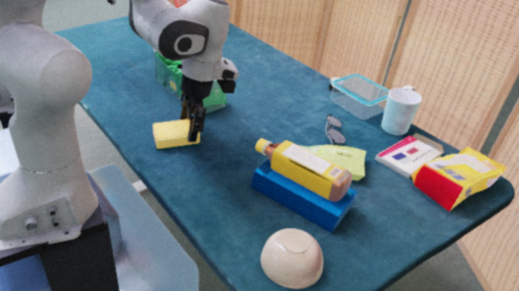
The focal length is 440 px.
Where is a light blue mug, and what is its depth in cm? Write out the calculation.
Position in the image: (402, 114)
Edge pixels: (389, 133), (409, 86)
Apparent size = sqrt((409 - 389)^2 + (133 - 86)^2) = 51 px
Actual size: about 12.9 cm
Depth = focal length * actual size / apparent size = 440 * 12.9 / 51 = 111.3 cm
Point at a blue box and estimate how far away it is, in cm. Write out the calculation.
Position in the image: (300, 198)
Edge pixels: (257, 168), (346, 213)
Apparent size = sqrt((346 - 257)^2 + (213 - 168)^2) = 100 px
Actual size: about 20.3 cm
Depth = focal length * actual size / apparent size = 440 * 20.3 / 100 = 89.3 cm
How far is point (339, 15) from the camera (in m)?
2.058
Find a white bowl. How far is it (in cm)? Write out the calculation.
Position in the image: (285, 268)
Edge pixels: (261, 258), (322, 258)
Apparent size = 322 - 261 = 61 px
Actual size: about 10.8 cm
Depth = focal length * actual size / apparent size = 440 * 10.8 / 61 = 77.9 cm
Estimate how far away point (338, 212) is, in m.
0.862
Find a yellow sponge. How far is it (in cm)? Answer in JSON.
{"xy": [174, 138], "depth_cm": 107.5}
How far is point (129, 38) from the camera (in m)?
1.603
